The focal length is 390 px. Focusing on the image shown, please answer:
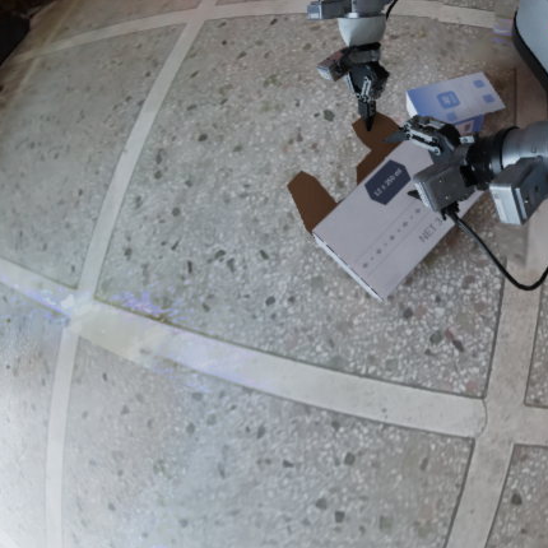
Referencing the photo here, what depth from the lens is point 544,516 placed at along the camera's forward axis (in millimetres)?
524

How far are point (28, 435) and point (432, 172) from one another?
129.3cm

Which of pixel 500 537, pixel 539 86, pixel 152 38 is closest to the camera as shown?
pixel 500 537

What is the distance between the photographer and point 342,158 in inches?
32.32

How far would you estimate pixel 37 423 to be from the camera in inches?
39.15

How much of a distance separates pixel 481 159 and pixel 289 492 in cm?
69.9

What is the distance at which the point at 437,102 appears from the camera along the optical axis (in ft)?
2.32

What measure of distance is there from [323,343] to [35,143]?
1.32 metres

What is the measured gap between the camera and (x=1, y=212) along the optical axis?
49.94 inches

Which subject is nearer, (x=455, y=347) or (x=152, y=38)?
(x=455, y=347)

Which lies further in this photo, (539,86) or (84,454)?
(84,454)

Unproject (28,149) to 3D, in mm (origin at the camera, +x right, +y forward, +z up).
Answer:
(-988, 1291, 454)

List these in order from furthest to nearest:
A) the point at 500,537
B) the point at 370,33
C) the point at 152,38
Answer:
1. the point at 152,38
2. the point at 500,537
3. the point at 370,33

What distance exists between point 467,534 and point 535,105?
37.26 inches

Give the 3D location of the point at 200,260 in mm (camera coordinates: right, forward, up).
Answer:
(-168, 888, 29)

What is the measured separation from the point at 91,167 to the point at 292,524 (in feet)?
3.61

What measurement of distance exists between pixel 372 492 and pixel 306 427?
184 millimetres

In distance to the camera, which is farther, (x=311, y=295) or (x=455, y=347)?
(x=311, y=295)

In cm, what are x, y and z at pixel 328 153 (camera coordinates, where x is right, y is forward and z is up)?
(11.5, 83.5, 26.8)

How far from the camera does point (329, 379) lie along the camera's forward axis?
0.73 m

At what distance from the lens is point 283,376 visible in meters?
0.77

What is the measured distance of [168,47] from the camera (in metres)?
1.13

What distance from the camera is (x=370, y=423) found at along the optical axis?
69.0 cm
